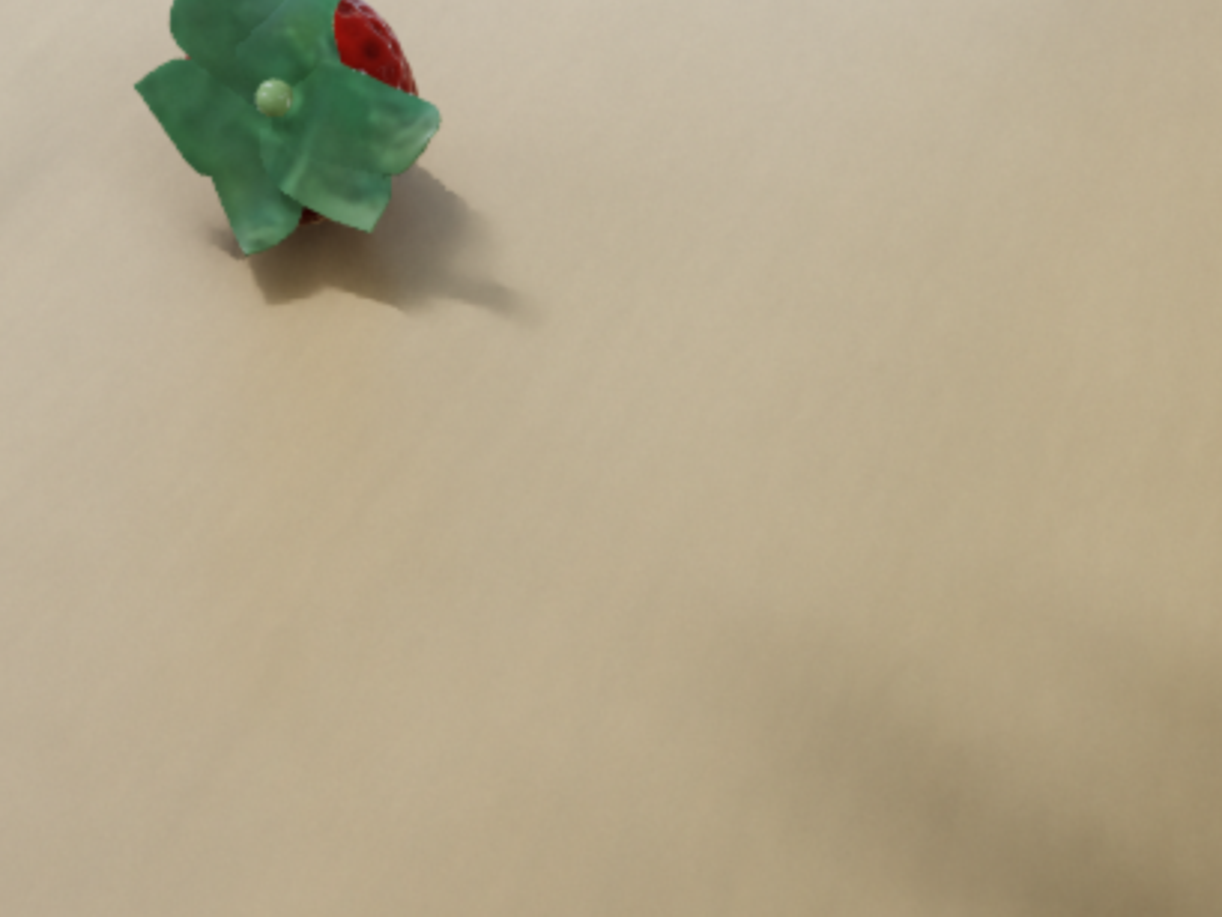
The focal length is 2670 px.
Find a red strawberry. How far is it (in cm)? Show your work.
Position in the image: (294, 123)
Edge pixels: (179, 149), (378, 18)
Apparent size = sqrt((378 - 179)^2 + (149 - 18)^2) = 238 px
Actual size ≈ 3.2 cm
Distance from the camera = focal length * actual size / apparent size = 2670 * 3.2 / 238 = 35.9 cm
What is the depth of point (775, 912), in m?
0.258
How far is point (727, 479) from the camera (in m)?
0.322
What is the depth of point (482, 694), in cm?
28.5
